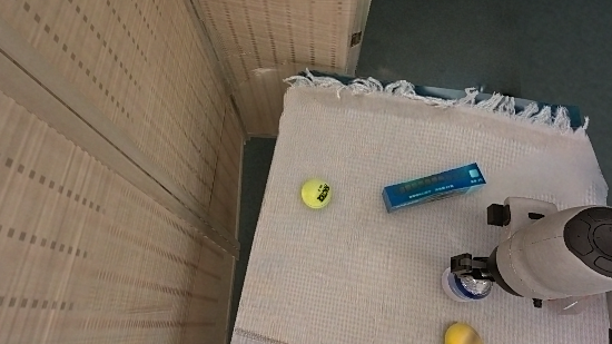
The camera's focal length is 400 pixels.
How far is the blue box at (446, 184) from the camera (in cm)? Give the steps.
True span ≈ 21.5 cm
Edges: (383, 201), (482, 175)
Apparent span = √((482 - 383)² + (201 - 175)²) = 102 px
Depth = focal length × true span / apparent span = 400 × 21.5 / 102 = 84.3 cm
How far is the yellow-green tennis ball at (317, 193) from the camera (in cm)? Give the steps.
True span ≈ 6.4 cm
Edges: (301, 193), (331, 193)
Apparent span = 331 - 301 = 30 px
Depth = focal length × true span / apparent span = 400 × 6.4 / 30 = 85.3 cm
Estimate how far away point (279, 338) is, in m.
0.781
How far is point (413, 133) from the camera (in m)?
0.964
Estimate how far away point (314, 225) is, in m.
0.879
